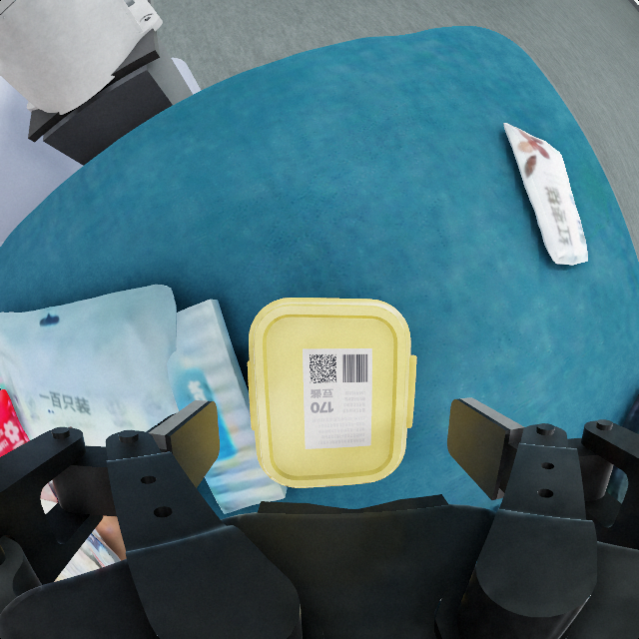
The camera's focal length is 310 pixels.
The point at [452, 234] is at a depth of 8 inches.
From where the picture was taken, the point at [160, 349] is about 7 inches away.
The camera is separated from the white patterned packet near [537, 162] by 7 inches.
